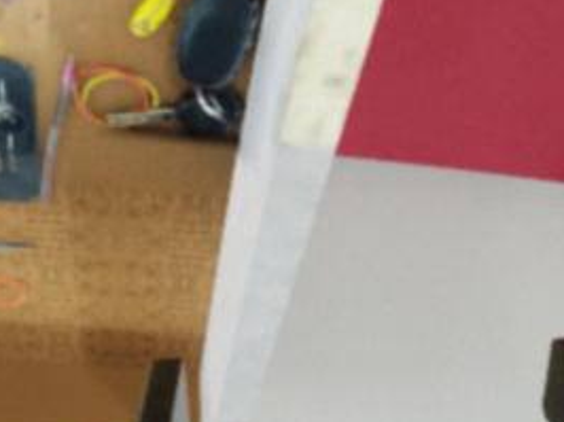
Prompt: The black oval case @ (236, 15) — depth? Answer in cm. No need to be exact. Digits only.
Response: 32

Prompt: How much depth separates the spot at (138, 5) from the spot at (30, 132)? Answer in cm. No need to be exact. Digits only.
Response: 6

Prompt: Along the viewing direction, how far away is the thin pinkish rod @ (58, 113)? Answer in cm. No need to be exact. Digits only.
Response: 36

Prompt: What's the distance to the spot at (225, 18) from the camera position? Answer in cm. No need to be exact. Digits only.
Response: 32

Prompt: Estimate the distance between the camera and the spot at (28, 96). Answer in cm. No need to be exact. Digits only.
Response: 35

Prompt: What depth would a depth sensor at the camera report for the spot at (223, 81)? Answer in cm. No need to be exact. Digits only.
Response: 35

